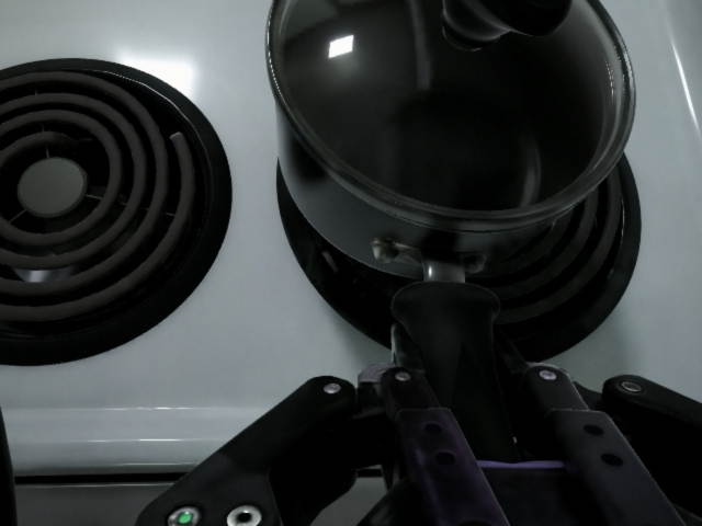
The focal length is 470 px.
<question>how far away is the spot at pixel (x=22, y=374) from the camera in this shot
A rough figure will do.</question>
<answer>roughly 24 cm</answer>
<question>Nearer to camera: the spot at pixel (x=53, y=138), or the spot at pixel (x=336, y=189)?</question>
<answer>the spot at pixel (x=336, y=189)</answer>
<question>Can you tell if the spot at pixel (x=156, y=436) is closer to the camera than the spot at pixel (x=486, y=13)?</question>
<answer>no</answer>
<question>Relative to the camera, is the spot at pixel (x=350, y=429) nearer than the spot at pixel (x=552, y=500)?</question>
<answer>no</answer>
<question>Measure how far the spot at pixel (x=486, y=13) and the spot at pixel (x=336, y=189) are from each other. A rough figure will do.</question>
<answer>roughly 7 cm</answer>
